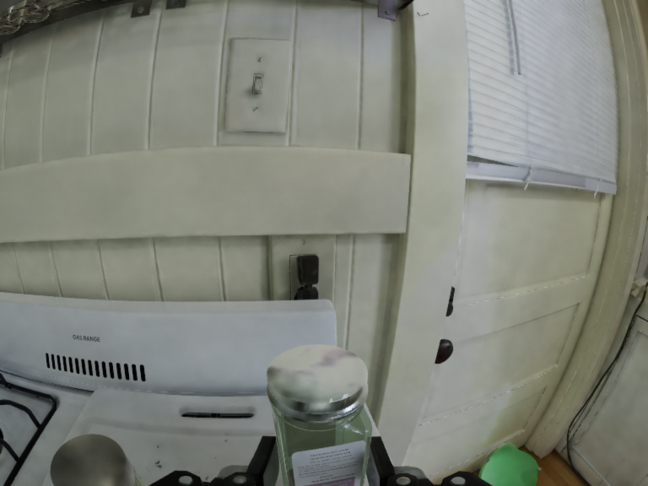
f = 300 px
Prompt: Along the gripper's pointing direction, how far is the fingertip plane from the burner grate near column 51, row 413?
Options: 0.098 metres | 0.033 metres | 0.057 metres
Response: 0.098 metres

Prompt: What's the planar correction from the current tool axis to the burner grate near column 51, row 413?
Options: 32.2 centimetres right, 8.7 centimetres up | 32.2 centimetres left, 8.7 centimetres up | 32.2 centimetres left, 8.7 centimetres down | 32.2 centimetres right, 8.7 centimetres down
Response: 32.2 centimetres left, 8.7 centimetres down

